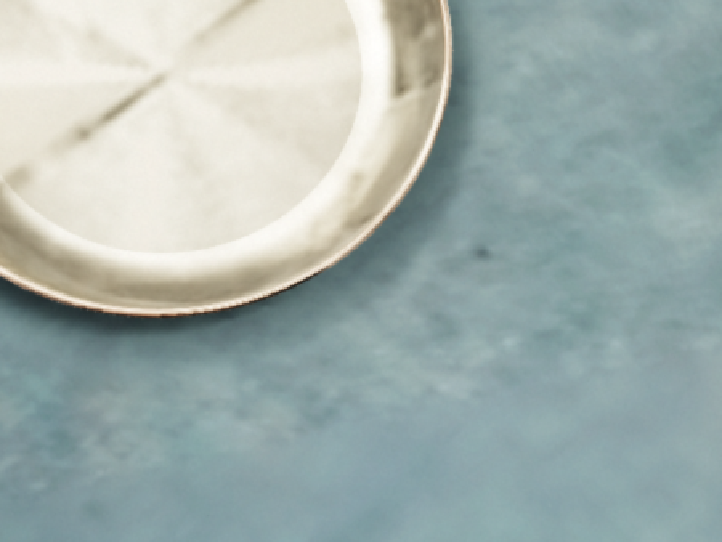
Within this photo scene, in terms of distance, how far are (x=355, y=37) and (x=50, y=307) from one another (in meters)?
0.100

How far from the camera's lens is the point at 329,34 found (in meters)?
1.587

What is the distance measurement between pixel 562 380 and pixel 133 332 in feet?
0.333

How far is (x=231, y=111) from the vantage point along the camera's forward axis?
1.579 metres

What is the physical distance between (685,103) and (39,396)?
0.170 metres

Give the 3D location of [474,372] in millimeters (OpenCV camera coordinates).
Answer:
(26, 24, 1551)

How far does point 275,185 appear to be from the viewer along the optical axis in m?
1.571

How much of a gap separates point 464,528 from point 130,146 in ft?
0.413

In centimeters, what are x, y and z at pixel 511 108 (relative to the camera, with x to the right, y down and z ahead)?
(3.6, -3.9, 157.9)

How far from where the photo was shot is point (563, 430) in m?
1.545

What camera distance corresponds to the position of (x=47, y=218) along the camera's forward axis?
1.569m

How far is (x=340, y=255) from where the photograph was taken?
5.084 feet

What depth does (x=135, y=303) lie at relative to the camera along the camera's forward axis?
5.092 feet

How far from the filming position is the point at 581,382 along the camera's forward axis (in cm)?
155.0
